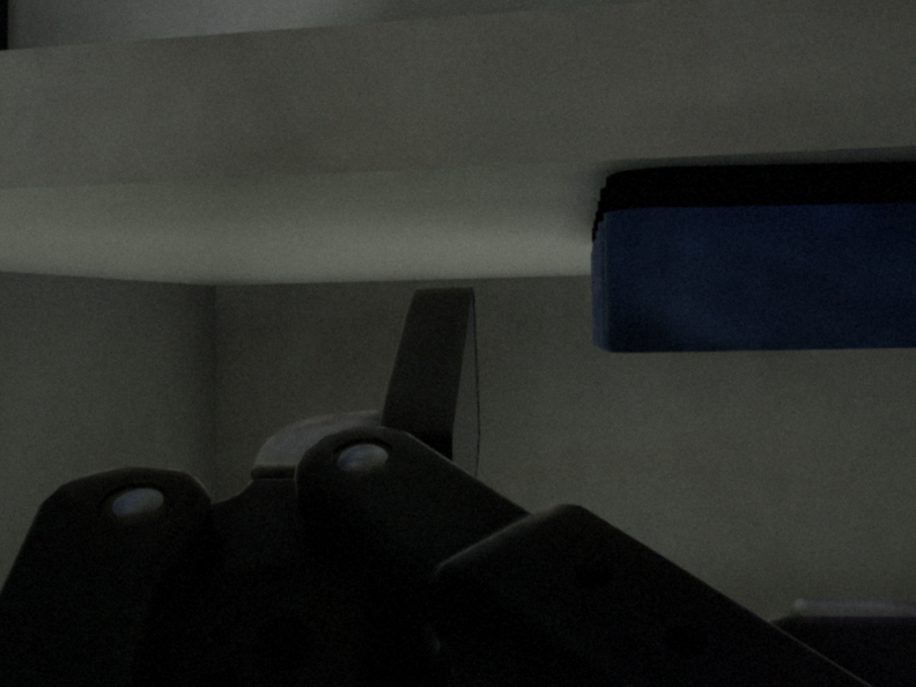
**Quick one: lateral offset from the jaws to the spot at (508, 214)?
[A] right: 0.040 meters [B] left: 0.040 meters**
[B]

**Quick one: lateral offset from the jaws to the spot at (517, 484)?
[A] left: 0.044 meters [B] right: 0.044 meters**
[A]

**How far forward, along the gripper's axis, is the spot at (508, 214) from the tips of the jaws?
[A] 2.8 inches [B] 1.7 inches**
[B]

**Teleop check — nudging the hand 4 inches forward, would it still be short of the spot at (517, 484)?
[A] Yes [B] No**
[A]

